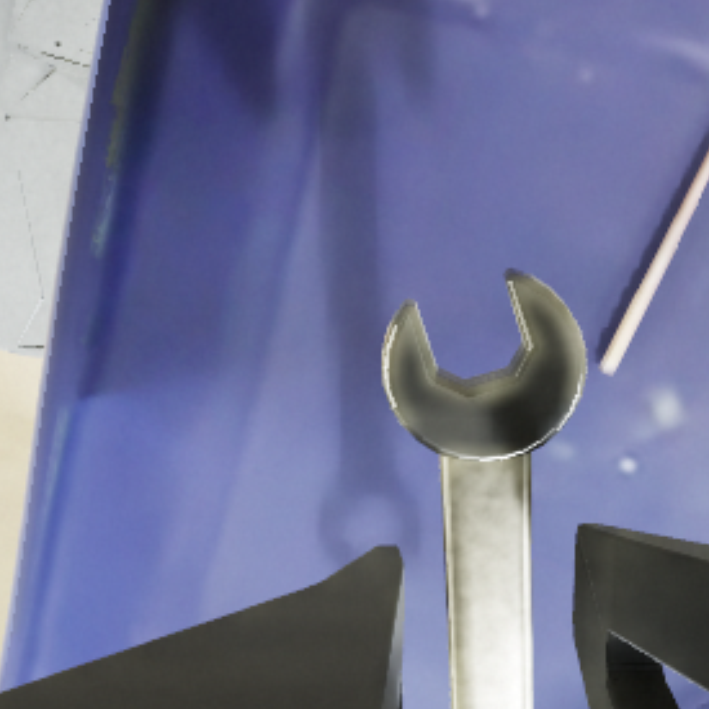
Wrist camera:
the wooden toothpick located at (x=653, y=274) vertical offset from gripper line, gripper frame:
29 mm up.
the wooden toothpick located at (x=653, y=274) ahead of fingertips along the gripper's pointing direction:
48 mm.
TCP lateral offset to the wooden toothpick located at (x=653, y=274):
33 mm to the right.
